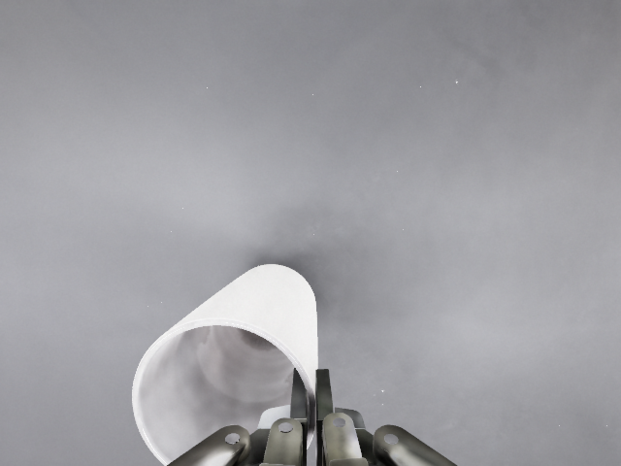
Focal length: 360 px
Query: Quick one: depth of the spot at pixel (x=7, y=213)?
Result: Approximately 31.3cm.
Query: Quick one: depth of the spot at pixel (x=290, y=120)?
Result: Approximately 28.6cm.
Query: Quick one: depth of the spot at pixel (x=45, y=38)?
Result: Approximately 28.7cm.
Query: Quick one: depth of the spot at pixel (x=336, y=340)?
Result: Approximately 31.5cm.
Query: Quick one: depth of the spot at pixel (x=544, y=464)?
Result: Approximately 32.3cm.
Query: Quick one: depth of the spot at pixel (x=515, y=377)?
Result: Approximately 31.1cm.
